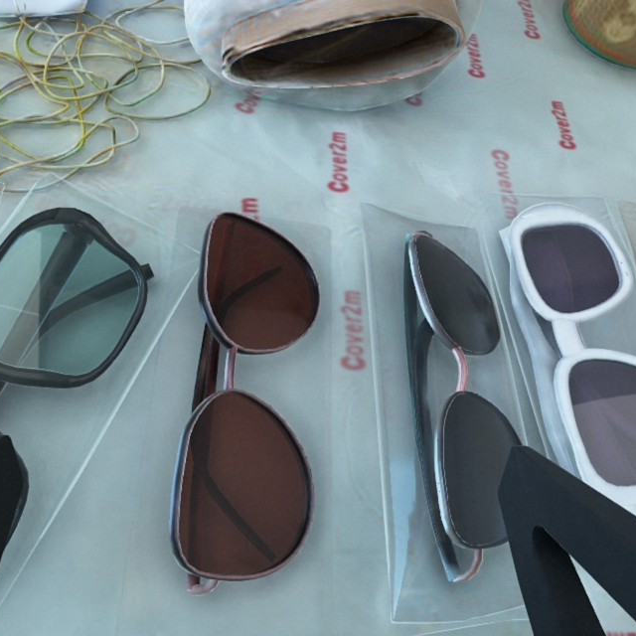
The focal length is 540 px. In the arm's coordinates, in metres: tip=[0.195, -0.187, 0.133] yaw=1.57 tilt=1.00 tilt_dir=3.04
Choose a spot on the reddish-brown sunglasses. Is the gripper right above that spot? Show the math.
Reddish-brown sunglasses: at (260, 501)
Going straight down, the gripper lands at: (227, 505)
Error right in the picture ≈ 0.012 m
Error up in the picture ≈ 0.002 m
Picture right, in the arm's axes = (cos(yaw), sin(yaw)) = (cos(1.57), sin(1.57)) = (0.001, 1.000)
Picture up, in the arm's axes = (-sin(yaw), cos(yaw)) = (-1.000, 0.001)
Move = error right · picture right + error up · picture up = 0.012 · (0.001, 1.000) + 0.002 · (-1.000, 0.001) = (-0.002, 0.012) m
New position = tip + move = (0.195, -0.187) + (-0.002, 0.012) = (0.193, -0.175) m
Distance to move = √((-0.002)² + 0.012²) = 0.012 m
Lined up (within 0.02 m)? 0.012 < 0.02, so yes
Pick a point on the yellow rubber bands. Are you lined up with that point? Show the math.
Yellow rubber bands: at (79, 113)
Going straight down, the gripper lands at: (227, 505)
Error right in the picture ≈ -0.079 m
Error up in the picture ≈ 0.178 m
Picture right, in the arm's axes = (cos(yaw), sin(yaw)) = (cos(1.57), sin(1.57)) = (0.001, 1.000)
Picture up, in the arm's axes = (-sin(yaw), cos(yaw)) = (-1.000, 0.001)
Move = error right · picture right + error up · picture up = -0.079 · (0.001, 1.000) + 0.178 · (-1.000, 0.001) = (-0.178, -0.079) m
New position = tip + move = (0.195, -0.187) + (-0.178, -0.079) = (0.017, -0.266) m
Distance to move = √((-0.178)² + (-0.079)²) = 0.195 m
Lined up (within 0.02 m)? 0.195 ≥ 0.02, so no
